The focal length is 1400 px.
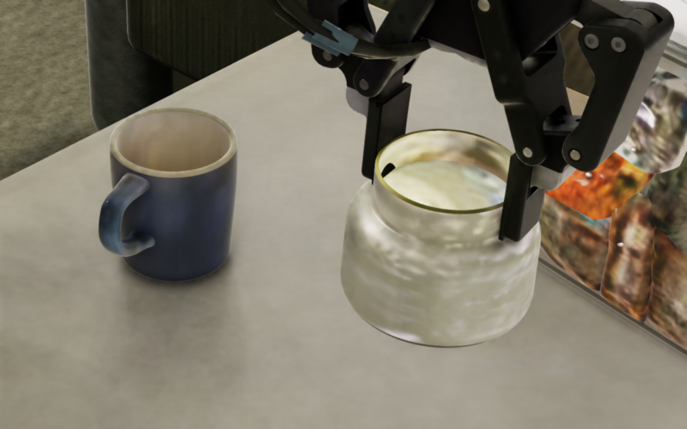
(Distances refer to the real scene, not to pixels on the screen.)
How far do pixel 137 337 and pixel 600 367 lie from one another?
0.704 ft

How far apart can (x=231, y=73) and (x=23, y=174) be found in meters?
0.16

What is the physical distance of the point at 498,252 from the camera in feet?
1.75

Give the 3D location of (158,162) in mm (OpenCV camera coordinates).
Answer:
(-93, -26, 699)

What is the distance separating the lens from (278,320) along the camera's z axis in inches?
26.00

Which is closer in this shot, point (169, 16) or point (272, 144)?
point (272, 144)

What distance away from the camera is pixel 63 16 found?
1837 mm

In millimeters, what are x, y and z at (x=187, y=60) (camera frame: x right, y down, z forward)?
(-135, -134, 1208)

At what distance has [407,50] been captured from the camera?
51.0cm

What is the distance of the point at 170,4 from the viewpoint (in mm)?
1191

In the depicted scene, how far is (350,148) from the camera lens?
0.79m

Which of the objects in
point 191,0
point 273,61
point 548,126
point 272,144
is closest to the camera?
point 548,126

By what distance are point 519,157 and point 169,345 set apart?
212 mm

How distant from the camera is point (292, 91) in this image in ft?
2.74

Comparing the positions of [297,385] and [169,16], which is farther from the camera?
[169,16]

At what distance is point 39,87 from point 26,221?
3.298ft

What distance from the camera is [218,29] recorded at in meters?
1.16
